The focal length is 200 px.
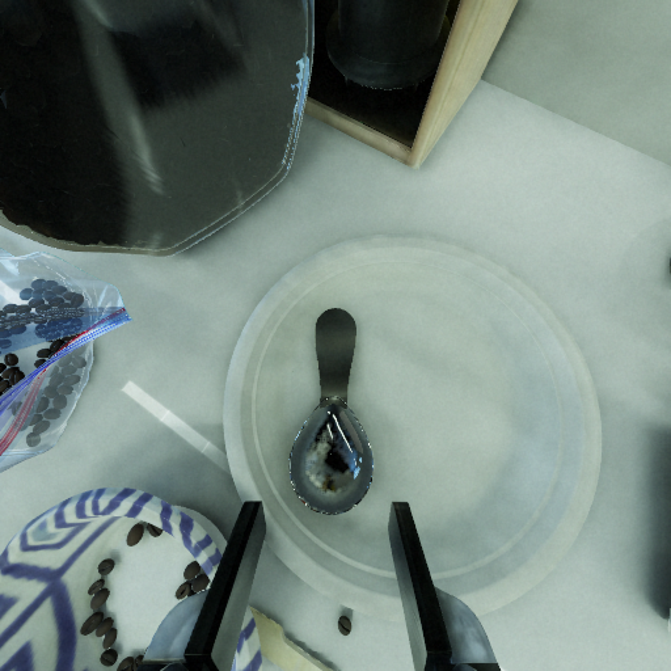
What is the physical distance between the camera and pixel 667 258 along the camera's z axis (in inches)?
6.19

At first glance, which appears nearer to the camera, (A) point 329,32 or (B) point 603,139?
(A) point 329,32

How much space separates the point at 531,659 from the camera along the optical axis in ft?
0.391

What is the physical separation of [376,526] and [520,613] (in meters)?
0.098

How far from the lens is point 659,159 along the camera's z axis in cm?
17.1

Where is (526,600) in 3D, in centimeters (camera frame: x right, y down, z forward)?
(11.6, 16.2, 12.4)

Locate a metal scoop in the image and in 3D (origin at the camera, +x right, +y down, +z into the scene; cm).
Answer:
(316,440), at (-1.2, 6.9, 13.2)

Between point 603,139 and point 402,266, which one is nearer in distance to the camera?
point 402,266

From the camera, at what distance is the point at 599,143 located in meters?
0.175

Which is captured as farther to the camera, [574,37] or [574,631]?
[574,37]

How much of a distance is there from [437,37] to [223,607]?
1.037 ft

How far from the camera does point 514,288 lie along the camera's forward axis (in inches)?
5.15

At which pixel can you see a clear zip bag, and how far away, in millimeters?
(38, 291), 113 millimeters

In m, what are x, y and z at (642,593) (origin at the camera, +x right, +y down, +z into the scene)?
(0.187, 0.157, 0.123)

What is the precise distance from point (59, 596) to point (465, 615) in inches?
8.58

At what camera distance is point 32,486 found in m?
0.138

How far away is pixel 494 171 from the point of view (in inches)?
6.78

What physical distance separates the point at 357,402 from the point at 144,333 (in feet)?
0.552

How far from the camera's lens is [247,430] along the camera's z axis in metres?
0.123
